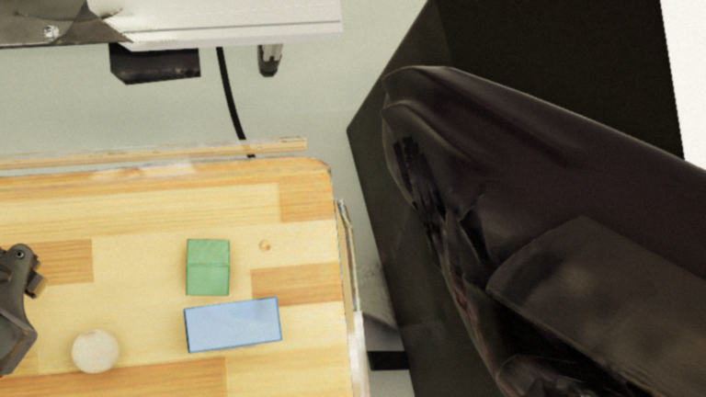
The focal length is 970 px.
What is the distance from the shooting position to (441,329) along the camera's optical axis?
3.367ft

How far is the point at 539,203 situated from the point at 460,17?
170 millimetres

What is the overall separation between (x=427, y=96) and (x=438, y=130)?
54 millimetres

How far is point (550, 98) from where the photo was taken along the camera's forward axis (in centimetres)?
79.9

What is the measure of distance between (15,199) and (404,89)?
344mm

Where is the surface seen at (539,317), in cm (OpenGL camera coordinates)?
(13.9, -8.9, -72.0)

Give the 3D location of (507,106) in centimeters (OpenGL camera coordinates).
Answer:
(12.2, 7.3, -76.0)

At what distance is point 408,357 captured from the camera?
1.218 metres

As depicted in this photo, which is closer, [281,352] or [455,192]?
[281,352]

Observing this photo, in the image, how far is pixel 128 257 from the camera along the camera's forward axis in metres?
0.674

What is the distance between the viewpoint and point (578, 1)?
0.818 m

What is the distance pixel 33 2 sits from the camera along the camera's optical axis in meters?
0.665

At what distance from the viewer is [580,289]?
72.8cm

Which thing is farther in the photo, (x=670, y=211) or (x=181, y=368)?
(x=670, y=211)

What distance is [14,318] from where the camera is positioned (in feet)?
1.749

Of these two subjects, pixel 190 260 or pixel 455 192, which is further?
pixel 455 192

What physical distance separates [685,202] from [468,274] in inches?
7.15
